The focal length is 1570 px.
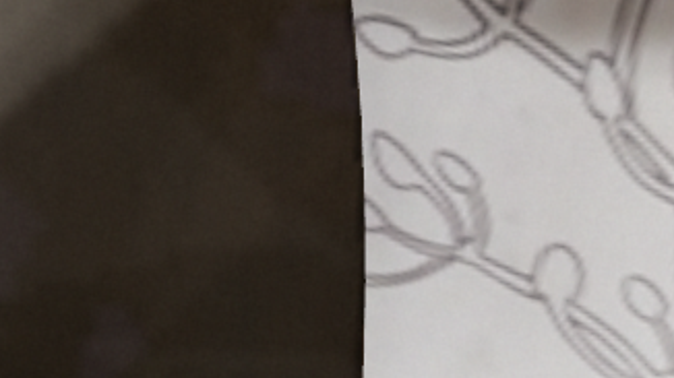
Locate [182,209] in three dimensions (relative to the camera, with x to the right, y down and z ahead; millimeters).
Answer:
(-8, 1, 79)

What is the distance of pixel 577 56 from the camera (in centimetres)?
12.5

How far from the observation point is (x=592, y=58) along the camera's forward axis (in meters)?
0.125

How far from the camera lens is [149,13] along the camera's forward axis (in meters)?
0.073

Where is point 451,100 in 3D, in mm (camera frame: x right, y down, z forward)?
(9, -7, 128)

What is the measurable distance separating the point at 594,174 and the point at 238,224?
0.057 m

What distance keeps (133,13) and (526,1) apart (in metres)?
0.056

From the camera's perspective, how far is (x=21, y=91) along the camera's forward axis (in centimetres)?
7.5

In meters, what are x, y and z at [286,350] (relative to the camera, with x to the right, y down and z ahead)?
(-0.003, 0.009, 0.085)

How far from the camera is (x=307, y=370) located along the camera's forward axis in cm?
8.6

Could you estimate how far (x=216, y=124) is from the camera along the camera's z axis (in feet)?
0.253

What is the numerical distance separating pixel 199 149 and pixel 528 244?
2.41 inches

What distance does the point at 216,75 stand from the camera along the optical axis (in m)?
0.076

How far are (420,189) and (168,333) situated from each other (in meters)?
0.052

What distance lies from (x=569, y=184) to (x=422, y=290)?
0.016 metres

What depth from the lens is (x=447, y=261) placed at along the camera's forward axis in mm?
135

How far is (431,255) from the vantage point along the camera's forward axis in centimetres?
13.5
